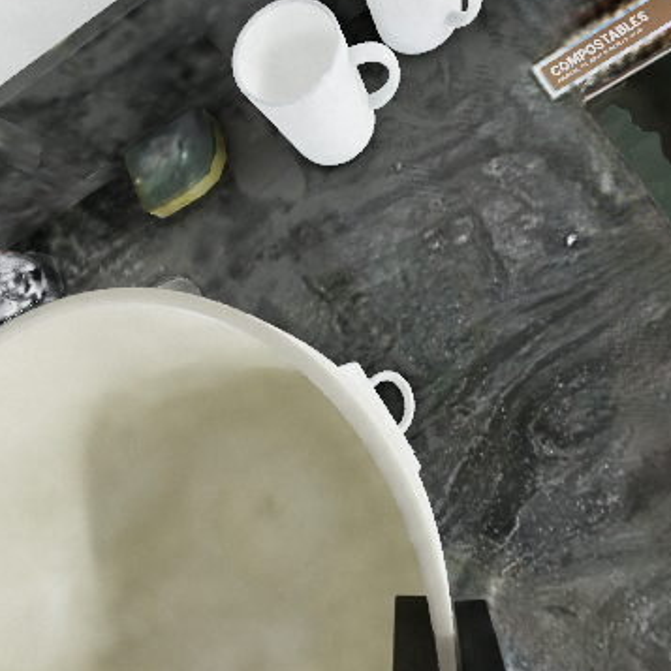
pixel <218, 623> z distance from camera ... 160 mm
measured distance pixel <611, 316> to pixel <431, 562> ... 262 mm
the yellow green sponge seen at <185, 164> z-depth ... 382 mm
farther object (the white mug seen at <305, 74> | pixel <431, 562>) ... The white mug seen at <305, 74>
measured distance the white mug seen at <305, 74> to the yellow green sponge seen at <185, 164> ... 135 mm
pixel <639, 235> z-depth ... 241 mm
